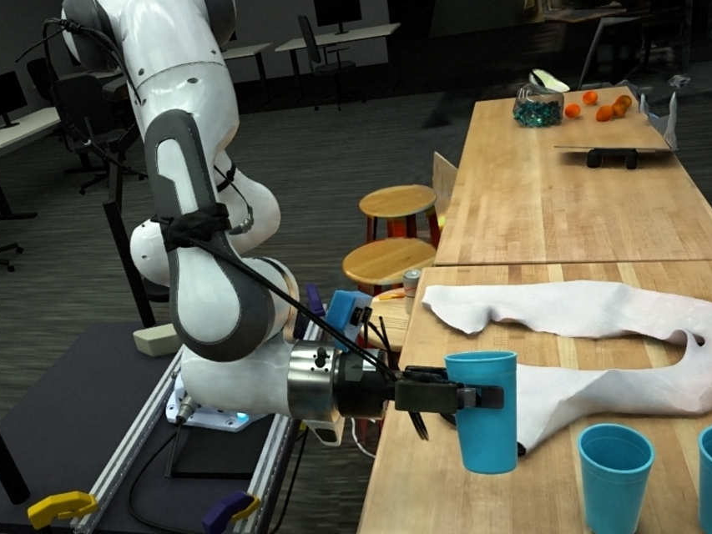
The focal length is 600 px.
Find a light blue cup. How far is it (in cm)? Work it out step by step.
Location: (479, 435)
Edges: (480, 351), (480, 473)
Apparent span = 473 - 351 = 122 px
Physical span ≈ 13.0 cm
Distance from the camera = focal length * physical span / apparent span = 600 * 13.0 / 122 = 63.9 cm
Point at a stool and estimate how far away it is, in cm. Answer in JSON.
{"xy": [395, 209], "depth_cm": 251.6}
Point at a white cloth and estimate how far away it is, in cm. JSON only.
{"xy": [546, 404], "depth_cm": 85.3}
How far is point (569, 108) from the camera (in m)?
2.169
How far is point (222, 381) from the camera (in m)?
0.656
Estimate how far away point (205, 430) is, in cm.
104.4
